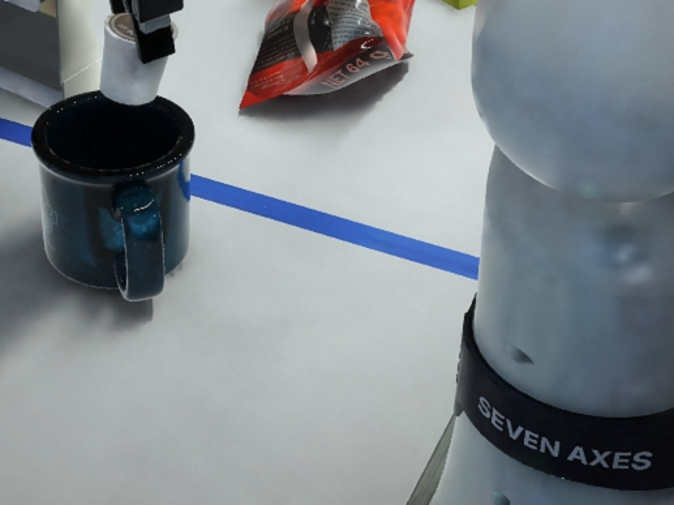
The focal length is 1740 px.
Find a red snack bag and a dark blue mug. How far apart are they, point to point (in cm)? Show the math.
Red snack bag: at (308, 37), depth ≈ 127.7 cm
Dark blue mug: at (121, 165), depth ≈ 116.5 cm
Difference in the image plane ≈ 15.8 cm
Depth difference = 127.7 - 116.5 = 11.2 cm
Straight-line distance = √(difference in the image plane² + depth difference²) = √(15.8² + 11.2²) = 19.4 cm
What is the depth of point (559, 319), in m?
0.724
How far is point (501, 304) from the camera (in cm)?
74.8
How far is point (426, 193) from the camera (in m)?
1.207
